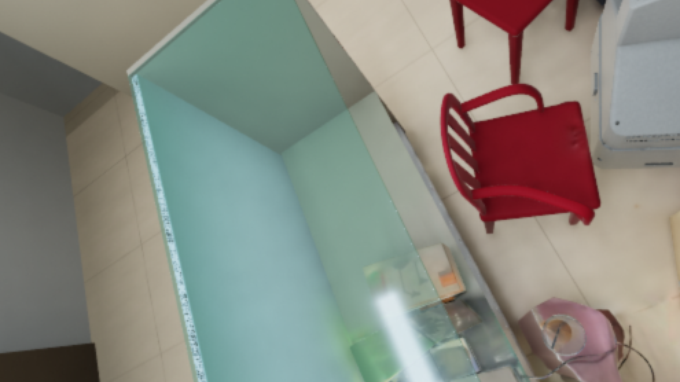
Input: What is the depth value of the red seat @ (524,143)?
Output: About 114.8 centimetres from the camera.
Input: which of pixel (514,80) and pixel (169,39) does the camera see from farther away
Output: Pixel (514,80), by depth.
Input: Which sits closer to the camera, pixel (565,106) or pixel (629,70), in this frame?
Output: Pixel (629,70) is nearer the lens.
Input: camera to pixel (573,143) distance pls
Output: Depth: 108.5 centimetres.
Input: Can you tell how far pixel (508,201) is from the camera?
Output: It's about 112.5 centimetres away.
Input: Determine the distance from the red seat @ (524,143) to pixel (508,201).
Output: approx 18.8 centimetres
Input: What is the depth value of pixel (447,106)?
Output: Close to 97.8 centimetres.
